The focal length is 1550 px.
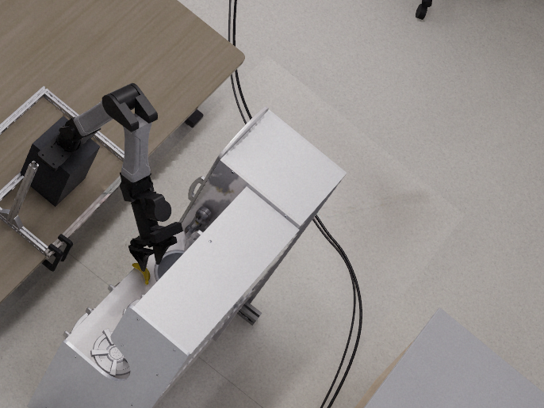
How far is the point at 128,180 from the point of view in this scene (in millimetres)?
4143

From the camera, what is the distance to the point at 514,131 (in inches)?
226.07

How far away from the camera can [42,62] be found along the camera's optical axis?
472.8 cm

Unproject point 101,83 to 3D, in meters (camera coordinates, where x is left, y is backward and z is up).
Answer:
(0.524, -4.766, 0.371)

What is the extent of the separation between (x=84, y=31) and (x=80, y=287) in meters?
0.804

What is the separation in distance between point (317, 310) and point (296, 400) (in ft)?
1.107

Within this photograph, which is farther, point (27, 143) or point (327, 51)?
point (327, 51)

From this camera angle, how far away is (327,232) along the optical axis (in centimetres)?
520.1

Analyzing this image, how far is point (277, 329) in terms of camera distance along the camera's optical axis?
4949 mm

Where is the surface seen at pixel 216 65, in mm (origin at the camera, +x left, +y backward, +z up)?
(177, -4959, 445)

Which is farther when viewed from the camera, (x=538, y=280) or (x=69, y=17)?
(x=538, y=280)

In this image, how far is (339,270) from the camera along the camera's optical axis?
5.150m

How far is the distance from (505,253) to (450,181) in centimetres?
32.1

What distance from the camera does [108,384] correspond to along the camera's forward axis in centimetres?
413.1

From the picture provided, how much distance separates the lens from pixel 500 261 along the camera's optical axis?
540.7 cm

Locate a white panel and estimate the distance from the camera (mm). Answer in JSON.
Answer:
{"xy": [247, 127], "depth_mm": 4187}

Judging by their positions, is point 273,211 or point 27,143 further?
point 27,143

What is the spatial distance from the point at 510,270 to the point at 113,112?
6.237 ft
